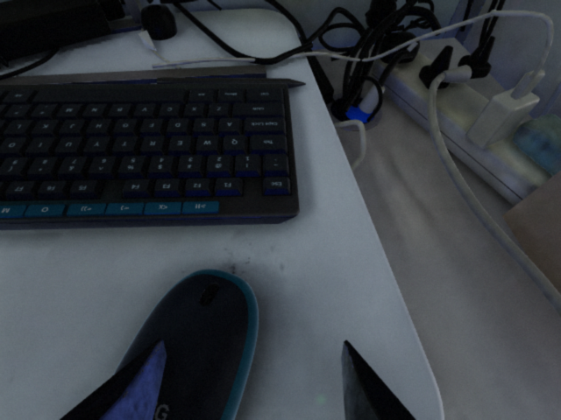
(1) Report the depth value at the black keyboard at x=231, y=166.
(A) 196 mm
(B) 44 mm
(C) 119 mm
(D) 72 mm
Solution: A
(2) need distance pixel x=423, y=41 to the black keyboard at x=231, y=166
(A) 412 mm
(B) 109 mm
(C) 264 mm
(D) 170 mm
Solution: A
(3) Tell me how far into the scene pixel x=31, y=106 sits, measured from the camera.
(A) 134 mm
(B) 80 mm
(C) 225 mm
Solution: C
